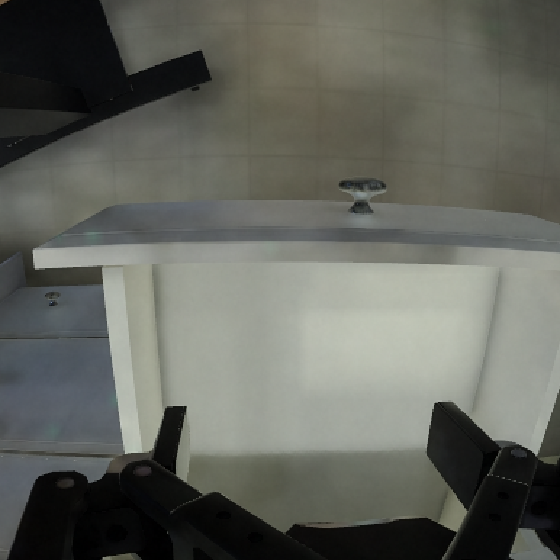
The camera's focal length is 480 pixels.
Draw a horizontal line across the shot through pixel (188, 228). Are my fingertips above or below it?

below

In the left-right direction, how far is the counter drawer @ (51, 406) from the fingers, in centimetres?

left 23.6 centimetres

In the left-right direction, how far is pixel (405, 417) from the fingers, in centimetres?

right 13.3 centimetres

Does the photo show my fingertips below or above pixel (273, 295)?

below

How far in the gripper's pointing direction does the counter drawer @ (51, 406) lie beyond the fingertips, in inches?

13.5 inches

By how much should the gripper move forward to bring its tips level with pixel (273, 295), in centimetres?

20.4 centimetres

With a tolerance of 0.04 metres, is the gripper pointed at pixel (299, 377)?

no

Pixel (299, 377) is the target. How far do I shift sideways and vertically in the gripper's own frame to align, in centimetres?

right 3.2 centimetres / down 7.0 centimetres

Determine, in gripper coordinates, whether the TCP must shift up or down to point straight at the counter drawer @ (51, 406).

down

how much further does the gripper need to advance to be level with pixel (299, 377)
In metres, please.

0.211 metres

